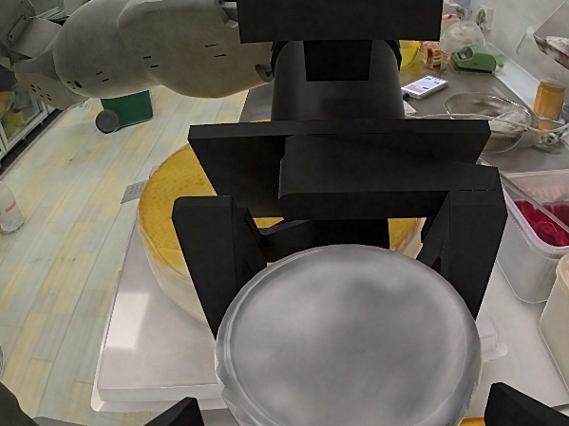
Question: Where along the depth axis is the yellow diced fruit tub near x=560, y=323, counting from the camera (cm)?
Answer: 36.2 centimetres

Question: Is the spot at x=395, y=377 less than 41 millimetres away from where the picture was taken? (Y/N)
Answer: N

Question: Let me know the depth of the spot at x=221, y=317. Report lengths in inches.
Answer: 4.6 inches

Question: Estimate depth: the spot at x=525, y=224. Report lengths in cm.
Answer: 42.0 centimetres

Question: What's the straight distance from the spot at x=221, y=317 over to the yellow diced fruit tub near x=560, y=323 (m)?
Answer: 0.405 metres

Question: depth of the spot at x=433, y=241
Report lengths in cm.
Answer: 13.6 centimetres

